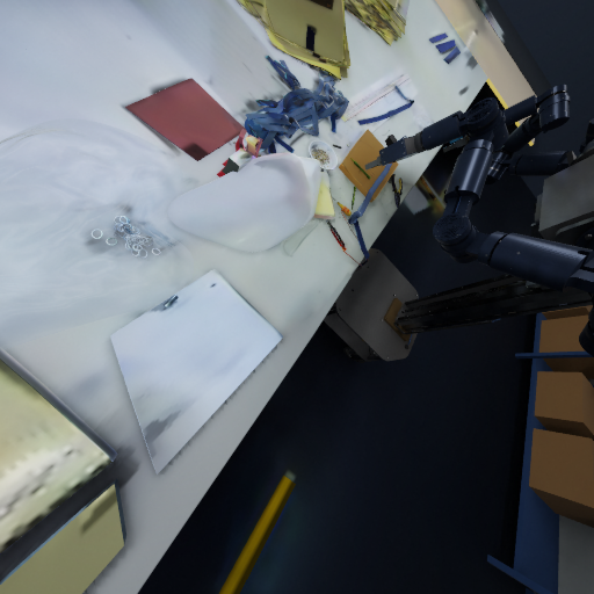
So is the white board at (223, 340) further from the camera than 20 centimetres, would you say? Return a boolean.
True
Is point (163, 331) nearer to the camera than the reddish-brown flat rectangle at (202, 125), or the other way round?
Point (163, 331) is closest.
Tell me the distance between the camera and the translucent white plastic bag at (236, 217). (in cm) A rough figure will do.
Somewhere near 57 centimetres.
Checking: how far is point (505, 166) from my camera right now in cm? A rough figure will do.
102 centimetres, roughly.
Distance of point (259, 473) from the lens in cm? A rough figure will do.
119 centimetres.
